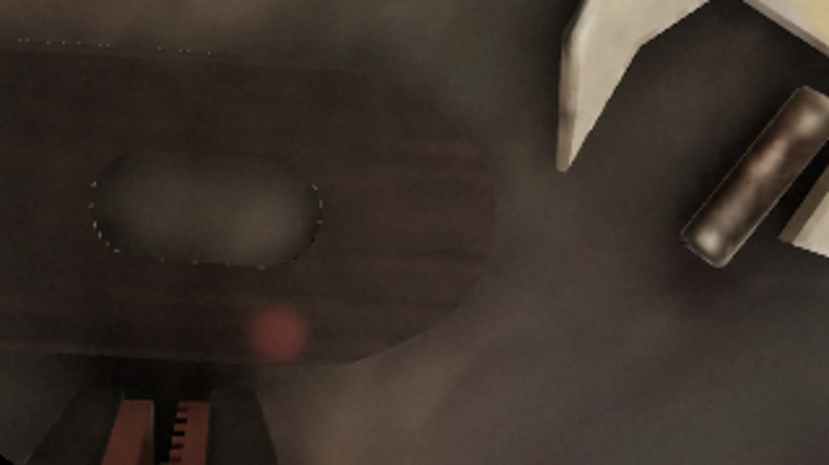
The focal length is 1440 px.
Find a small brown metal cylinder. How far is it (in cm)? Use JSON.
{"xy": [749, 183], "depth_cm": 13.6}
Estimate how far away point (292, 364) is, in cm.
14.2
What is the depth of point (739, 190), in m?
0.136
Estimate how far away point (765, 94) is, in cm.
14.0
